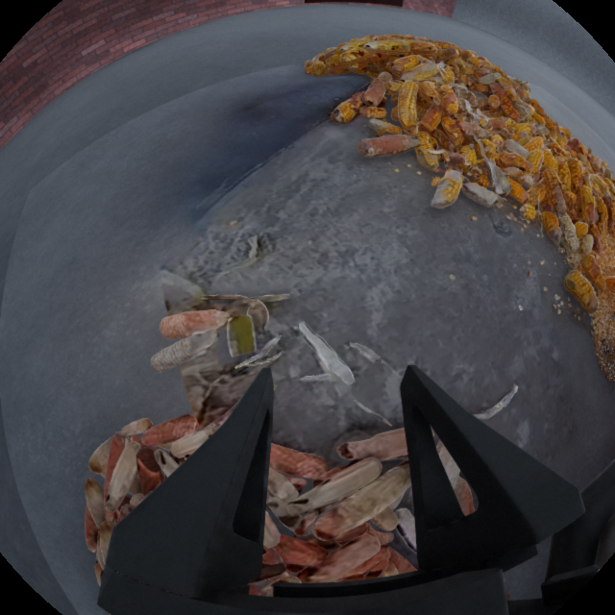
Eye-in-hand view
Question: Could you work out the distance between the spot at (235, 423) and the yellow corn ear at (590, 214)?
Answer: ~0.636 m

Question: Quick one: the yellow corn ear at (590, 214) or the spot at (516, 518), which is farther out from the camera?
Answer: The yellow corn ear at (590, 214), I'd say.

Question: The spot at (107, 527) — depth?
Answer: 0.156 m or so.

